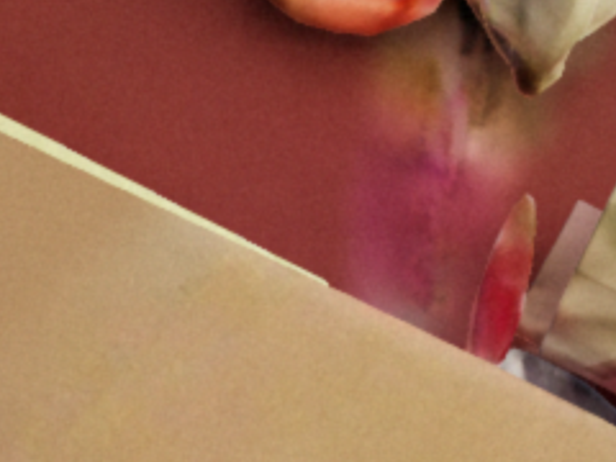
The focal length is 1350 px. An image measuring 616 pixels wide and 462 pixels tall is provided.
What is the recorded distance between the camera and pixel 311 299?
0.429 m

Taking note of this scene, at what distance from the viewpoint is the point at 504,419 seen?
1.333 feet

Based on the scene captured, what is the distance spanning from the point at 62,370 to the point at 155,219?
0.059 meters

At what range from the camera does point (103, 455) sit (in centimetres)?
44.9

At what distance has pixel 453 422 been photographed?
0.412 metres

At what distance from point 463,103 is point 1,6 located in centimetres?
26.2

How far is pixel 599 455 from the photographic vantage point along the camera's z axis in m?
0.397

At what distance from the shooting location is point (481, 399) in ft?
1.342

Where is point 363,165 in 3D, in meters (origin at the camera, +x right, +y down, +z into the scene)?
(0.029, -0.034, 0.707)

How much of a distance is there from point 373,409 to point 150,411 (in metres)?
0.076

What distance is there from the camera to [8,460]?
45.9 cm

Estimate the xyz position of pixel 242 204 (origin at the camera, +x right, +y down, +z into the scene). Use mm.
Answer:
(-33, -14, 688)

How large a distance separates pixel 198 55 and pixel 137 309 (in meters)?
0.318

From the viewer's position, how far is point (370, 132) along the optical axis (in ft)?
2.364

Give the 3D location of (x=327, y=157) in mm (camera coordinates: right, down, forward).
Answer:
(10, -38, 708)

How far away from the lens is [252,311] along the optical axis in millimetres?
435
